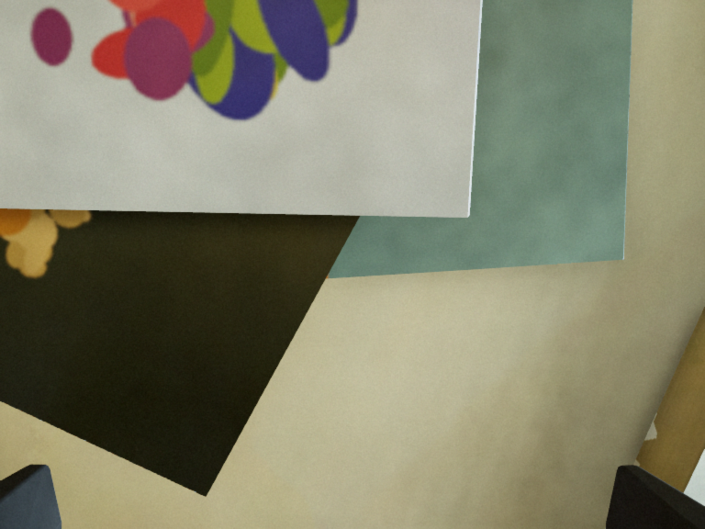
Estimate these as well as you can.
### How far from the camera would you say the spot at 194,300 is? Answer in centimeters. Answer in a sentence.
The spot at 194,300 is at a depth of 10.2 centimeters.

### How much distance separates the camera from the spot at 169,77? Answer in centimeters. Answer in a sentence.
From the viewpoint of this photo, the spot at 169,77 is 8.8 centimeters away.

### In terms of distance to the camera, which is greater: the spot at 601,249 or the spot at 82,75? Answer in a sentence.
Checking the spot at 601,249 against the spot at 82,75, the farther from the camera turns out to be the spot at 601,249.

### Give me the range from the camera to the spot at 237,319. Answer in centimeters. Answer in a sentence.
The distance between the lens and the spot at 237,319 is 10.3 centimeters.

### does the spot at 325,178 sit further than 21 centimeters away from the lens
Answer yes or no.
no

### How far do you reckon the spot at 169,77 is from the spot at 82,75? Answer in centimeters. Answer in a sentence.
The 3D distance between the spot at 169,77 and the spot at 82,75 comes to 1.1 centimeters.

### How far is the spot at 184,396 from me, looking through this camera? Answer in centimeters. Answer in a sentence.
Along the camera's viewing axis, the spot at 184,396 is 10.5 centimeters out.

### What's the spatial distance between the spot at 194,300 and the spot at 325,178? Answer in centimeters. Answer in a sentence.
The vector from the spot at 194,300 to the spot at 325,178 has a length of 2.7 centimeters.

